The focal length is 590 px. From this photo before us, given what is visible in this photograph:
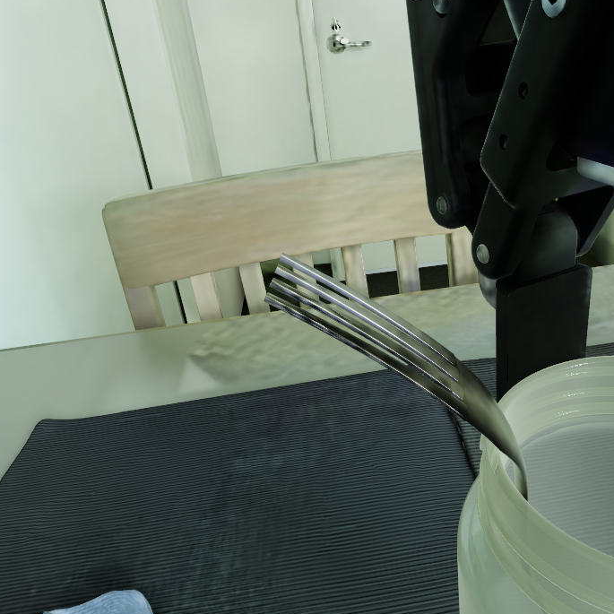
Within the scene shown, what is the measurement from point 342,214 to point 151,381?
0.292 m

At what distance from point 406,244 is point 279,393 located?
0.971ft

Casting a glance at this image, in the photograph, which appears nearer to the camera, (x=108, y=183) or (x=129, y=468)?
(x=129, y=468)

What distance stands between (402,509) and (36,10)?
168.4 cm

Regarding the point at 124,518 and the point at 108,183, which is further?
the point at 108,183

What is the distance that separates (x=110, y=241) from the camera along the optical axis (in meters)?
0.657

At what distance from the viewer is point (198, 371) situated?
0.551 meters

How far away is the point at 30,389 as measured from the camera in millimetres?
566

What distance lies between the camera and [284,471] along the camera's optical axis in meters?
0.410

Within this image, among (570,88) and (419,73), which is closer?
(570,88)

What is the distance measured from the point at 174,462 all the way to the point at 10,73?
5.174 ft

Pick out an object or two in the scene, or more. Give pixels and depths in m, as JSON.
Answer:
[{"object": "fork", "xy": [461, 398], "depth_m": 0.102}]

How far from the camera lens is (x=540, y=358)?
0.447 feet

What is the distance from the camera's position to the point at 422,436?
42.0 cm

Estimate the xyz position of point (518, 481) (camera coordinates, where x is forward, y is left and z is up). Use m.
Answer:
(0.112, -0.041, -0.034)

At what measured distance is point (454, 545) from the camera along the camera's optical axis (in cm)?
33.3

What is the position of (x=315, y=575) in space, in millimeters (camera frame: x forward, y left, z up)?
(332, -5, -150)

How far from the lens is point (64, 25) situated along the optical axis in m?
1.591
